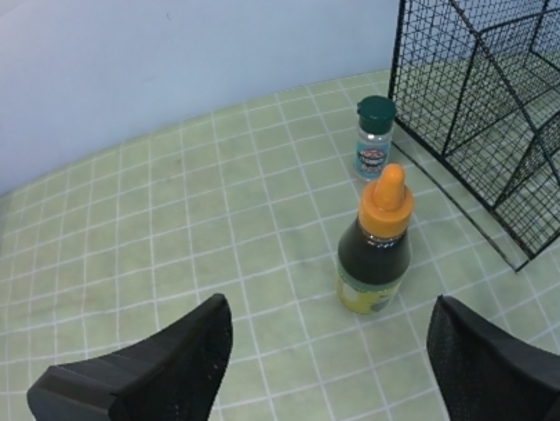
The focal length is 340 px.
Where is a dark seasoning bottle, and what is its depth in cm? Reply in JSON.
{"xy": [377, 283], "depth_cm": 23.1}
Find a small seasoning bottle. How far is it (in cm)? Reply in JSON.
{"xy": [367, 164], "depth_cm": 35.5}
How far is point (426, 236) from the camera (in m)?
0.34
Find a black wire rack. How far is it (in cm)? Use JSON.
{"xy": [399, 123], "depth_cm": 37.0}
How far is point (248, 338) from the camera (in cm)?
30.1
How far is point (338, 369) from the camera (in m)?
0.28
